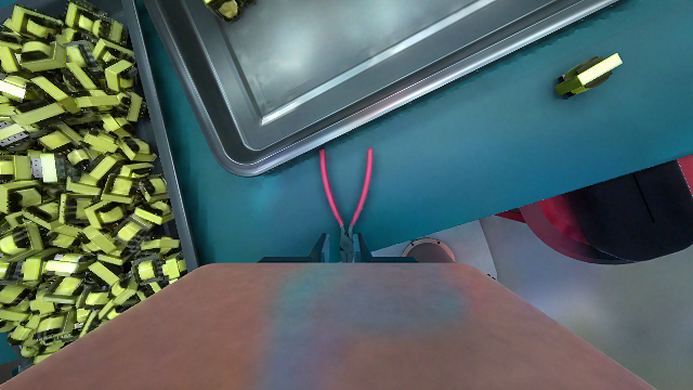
Prompt: Should the gripper go up or down in the onboard camera view so it's aimed squarely at point x=278, y=189?
Response: up

Prompt: Would a 1.3 in advance of the TCP along its approach vector fall short of the red handled needle nose pliers? (Y/N)
Response: N

Prompt: Along the gripper's own up/down axis, how far is point x=286, y=4 from the gripper's pointing line (inches)?
Response: up: 8.3

Prompt: Is the gripper to the left of point x=278, y=189 in the image? (Y/N)
Response: N

